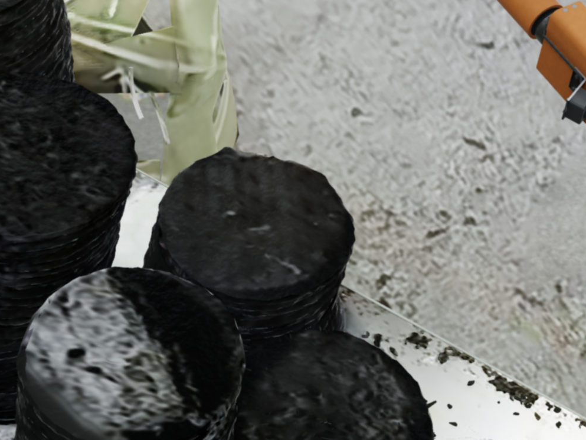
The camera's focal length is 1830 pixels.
distance from camera to pixel (x=0, y=46)?
A: 4.88 m B: 1.93 m C: 3.07 m D: 1.21 m
B

How far from the camera would you say pixel (x=137, y=90) is?
A: 2.65 m B: 1.70 m
A

Pixel (x=62, y=167) — depth?
A: 1.80 m B: 3.55 m
A

What's the z-distance of pixel (x=571, y=16) from the camera?
A: 3.44 m B: 1.75 m C: 0.89 m
B

Please tell me the depth of pixel (x=290, y=359) as seen from the camera.
A: 3.12 m B: 1.73 m
B

What's the camera depth reading for pixel (x=511, y=11)?
A: 0.68 m B: 0.42 m C: 1.11 m D: 1.81 m
D

